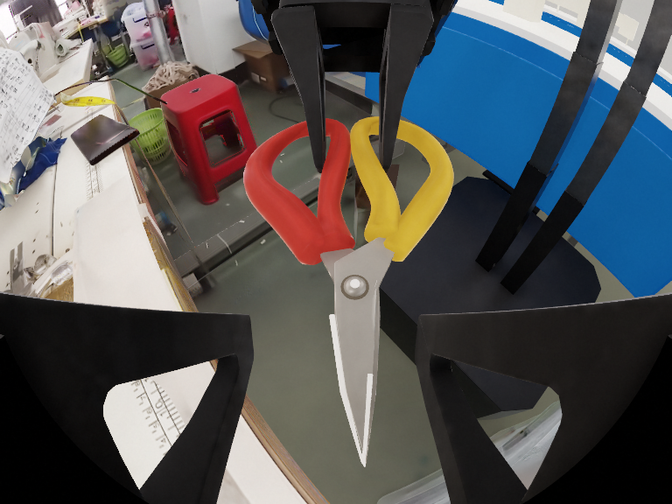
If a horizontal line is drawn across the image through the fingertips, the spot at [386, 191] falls above it.
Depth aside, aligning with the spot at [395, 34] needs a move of 2.6 centimeters right and 11.4 centimeters up.
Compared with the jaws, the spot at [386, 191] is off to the right.
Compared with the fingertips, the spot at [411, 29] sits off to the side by 3.4 centimeters right.
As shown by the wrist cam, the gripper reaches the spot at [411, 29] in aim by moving up.
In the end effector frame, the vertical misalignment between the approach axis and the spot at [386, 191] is 4.3 centimeters up.
